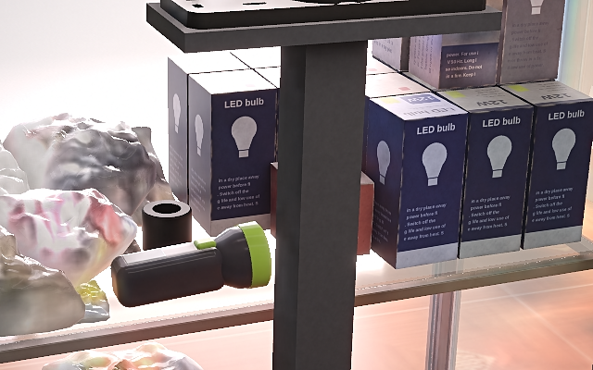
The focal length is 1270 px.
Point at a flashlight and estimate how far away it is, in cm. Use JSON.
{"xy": [231, 256], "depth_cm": 121.1}
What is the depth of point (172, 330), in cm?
118.4
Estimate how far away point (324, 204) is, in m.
0.82
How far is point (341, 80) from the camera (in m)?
0.80
